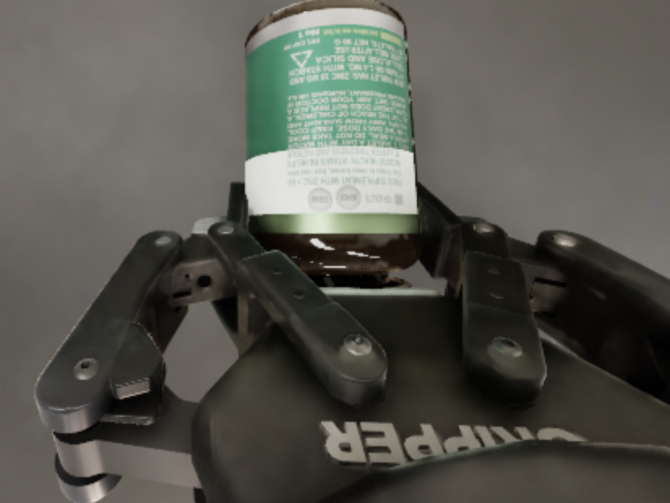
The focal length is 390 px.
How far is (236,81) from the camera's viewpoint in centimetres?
21.0

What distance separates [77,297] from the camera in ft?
0.751

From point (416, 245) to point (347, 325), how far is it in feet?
0.211

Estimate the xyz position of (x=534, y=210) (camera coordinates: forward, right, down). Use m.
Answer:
(0.262, 0.102, -0.030)

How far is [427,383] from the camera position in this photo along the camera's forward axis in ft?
0.275

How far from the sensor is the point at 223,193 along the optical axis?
0.746 feet

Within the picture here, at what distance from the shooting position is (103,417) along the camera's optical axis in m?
0.069

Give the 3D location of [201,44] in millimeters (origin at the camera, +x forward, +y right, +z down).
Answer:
(200, -79, -124)

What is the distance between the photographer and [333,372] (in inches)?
2.91

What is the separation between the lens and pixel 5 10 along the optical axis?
16.9 cm

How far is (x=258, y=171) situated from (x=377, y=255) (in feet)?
0.153

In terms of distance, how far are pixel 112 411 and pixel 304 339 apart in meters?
0.037

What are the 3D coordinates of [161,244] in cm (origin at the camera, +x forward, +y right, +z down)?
(10.3, -5.1, -0.2)

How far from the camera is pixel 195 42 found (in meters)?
0.199

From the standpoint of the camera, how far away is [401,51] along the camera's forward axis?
135mm

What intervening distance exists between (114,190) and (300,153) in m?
0.157
